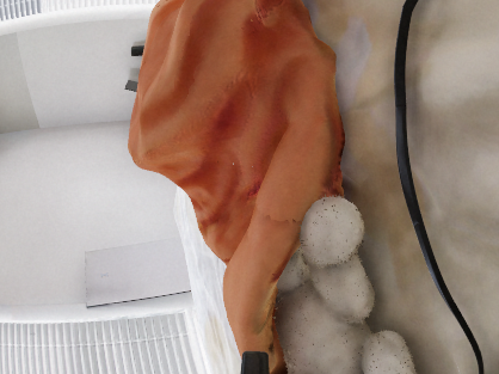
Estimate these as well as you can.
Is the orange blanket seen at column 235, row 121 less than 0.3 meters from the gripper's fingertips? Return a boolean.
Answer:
True
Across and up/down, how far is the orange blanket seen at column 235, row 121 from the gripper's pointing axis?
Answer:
0.016 meters left, then 0.100 meters up
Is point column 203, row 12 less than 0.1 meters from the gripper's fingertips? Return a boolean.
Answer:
False
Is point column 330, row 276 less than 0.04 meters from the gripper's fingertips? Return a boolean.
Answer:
False
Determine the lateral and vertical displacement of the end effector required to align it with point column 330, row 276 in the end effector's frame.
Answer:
0.041 meters right, then 0.015 meters up
